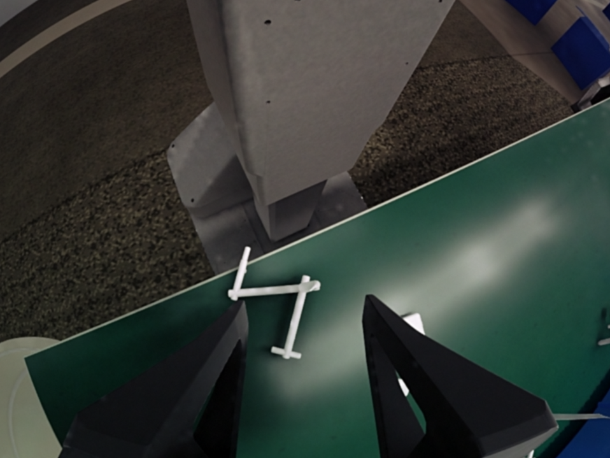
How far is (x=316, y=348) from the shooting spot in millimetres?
171

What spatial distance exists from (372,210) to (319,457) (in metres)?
0.17

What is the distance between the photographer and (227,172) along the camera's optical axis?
711mm

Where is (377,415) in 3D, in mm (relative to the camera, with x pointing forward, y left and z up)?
(84, -24, -62)

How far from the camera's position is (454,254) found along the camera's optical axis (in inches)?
7.63

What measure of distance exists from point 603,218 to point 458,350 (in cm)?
26.6

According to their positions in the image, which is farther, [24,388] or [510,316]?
[24,388]

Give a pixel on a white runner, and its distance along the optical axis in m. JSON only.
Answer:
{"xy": [288, 353], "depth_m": 0.159}

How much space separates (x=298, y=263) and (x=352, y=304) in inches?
1.66

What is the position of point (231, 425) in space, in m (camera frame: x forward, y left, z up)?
(0.081, 0.024, -0.064)

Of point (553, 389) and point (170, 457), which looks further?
point (553, 389)

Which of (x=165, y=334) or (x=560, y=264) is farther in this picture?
(x=560, y=264)

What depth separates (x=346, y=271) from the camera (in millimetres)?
184

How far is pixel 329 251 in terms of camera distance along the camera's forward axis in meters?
0.19

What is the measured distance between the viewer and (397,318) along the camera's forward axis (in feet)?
0.27

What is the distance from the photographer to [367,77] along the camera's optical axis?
0.23 meters

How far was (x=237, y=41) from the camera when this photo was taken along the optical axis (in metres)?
0.14

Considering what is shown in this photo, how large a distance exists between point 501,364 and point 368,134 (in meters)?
0.30
